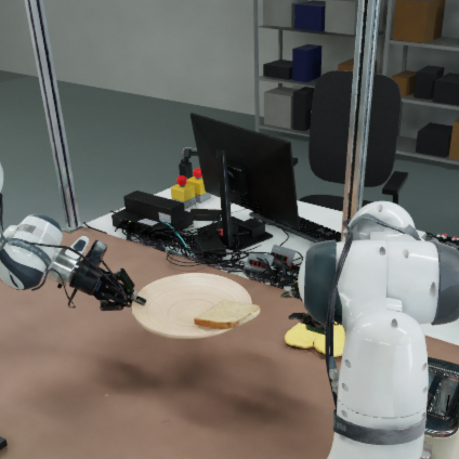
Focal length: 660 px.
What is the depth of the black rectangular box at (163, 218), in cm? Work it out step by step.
Real span: about 25.4 cm
Endpoints: (125, 208), (190, 225)
Span in pixels = sqrt((190 - 125)^2 + (225 - 208)^2) = 67 px
Depth = focal length * real span / span in pixels = 660 * 25.4 / 67 = 250.2 cm
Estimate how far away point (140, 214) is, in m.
2.508
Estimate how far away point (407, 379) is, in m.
0.754
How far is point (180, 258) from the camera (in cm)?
230.7
